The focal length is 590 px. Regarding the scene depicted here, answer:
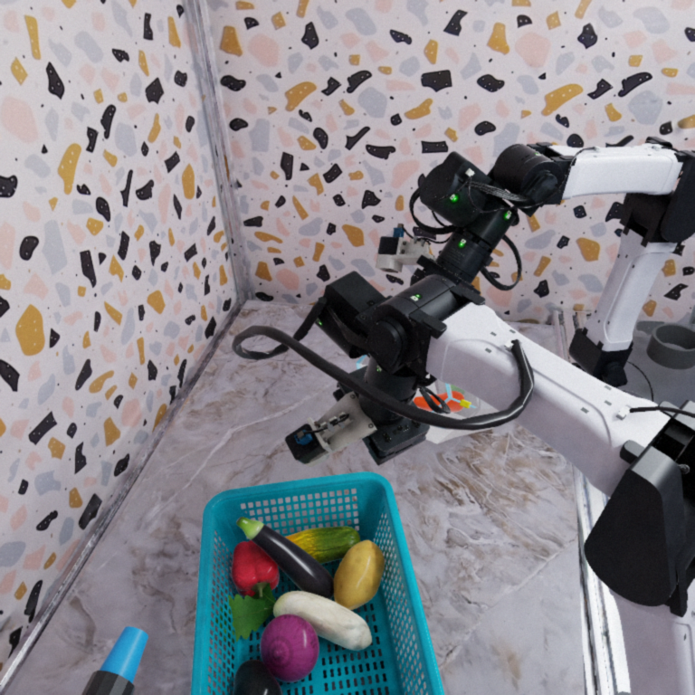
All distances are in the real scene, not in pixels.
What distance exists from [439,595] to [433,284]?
486mm

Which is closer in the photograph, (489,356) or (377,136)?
(489,356)

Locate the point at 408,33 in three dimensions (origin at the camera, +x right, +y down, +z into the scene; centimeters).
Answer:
(11.2, -57.4, 108.2)

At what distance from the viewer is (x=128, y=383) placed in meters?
1.02

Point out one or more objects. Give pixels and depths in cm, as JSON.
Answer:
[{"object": "blue toy microphone", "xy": [128, 664], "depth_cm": 47.3}, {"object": "teal plastic basket", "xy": [376, 491], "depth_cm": 83.6}, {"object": "dark eggplant", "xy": [304, 565], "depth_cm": 77.7}, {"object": "purple onion", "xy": [290, 633], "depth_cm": 70.1}, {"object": "dark grey ring", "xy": [668, 355], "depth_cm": 114.1}, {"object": "yellow brown potato", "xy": [353, 578], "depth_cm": 76.1}]

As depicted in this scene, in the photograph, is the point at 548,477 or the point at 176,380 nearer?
the point at 548,477

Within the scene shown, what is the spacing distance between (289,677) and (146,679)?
0.613 ft

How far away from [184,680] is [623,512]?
59.1cm

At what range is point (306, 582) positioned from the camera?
2.538 feet

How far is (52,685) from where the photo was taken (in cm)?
73.1

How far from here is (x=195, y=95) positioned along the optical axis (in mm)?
1146

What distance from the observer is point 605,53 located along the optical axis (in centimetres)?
104.0

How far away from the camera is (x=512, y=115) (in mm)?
1128

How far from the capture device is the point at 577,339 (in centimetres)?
99.8

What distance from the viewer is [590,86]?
1073mm

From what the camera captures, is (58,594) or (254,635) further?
(58,594)

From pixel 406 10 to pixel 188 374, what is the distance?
813 mm

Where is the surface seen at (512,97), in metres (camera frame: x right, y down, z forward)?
(0.311, -0.471, 1.111)
